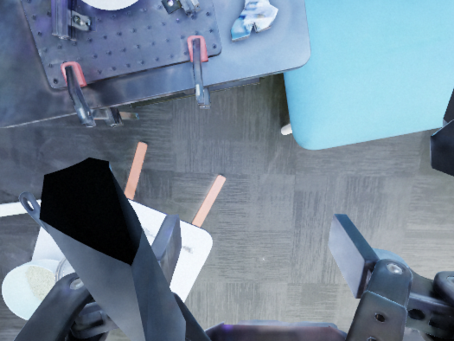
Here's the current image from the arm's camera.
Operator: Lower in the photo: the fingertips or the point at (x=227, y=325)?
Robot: the point at (x=227, y=325)
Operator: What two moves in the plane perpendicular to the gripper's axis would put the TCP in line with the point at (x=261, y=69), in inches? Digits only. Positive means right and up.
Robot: [+1.4, +3.1]
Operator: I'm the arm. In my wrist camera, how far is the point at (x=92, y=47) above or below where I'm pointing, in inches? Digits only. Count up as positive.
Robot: +4.5
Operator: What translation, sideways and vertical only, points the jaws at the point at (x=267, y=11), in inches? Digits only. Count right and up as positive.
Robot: [+1.6, +6.5]
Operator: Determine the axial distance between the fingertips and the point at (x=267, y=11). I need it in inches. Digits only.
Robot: 14.2
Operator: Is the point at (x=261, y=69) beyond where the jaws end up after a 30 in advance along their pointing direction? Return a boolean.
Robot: false
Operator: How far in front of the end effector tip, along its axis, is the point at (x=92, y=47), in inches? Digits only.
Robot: 13.7
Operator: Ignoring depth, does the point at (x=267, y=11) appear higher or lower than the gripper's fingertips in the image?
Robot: higher
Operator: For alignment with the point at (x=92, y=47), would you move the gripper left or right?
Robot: left
